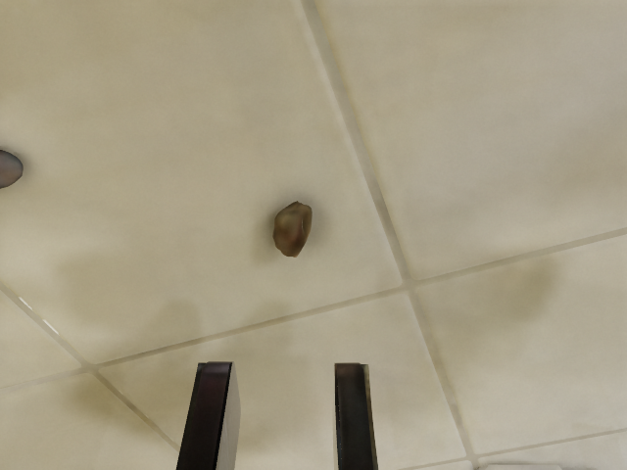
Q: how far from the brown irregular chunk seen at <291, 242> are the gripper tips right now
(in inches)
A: About 1.4 inches.
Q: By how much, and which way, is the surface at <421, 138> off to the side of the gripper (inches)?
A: Right 1.3 inches.
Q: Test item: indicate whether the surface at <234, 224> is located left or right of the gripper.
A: Left.
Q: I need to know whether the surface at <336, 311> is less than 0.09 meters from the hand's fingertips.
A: Yep.
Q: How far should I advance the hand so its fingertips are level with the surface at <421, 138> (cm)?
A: About 4.0 centimeters.
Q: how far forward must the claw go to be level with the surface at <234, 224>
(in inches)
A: About 1.6 inches.
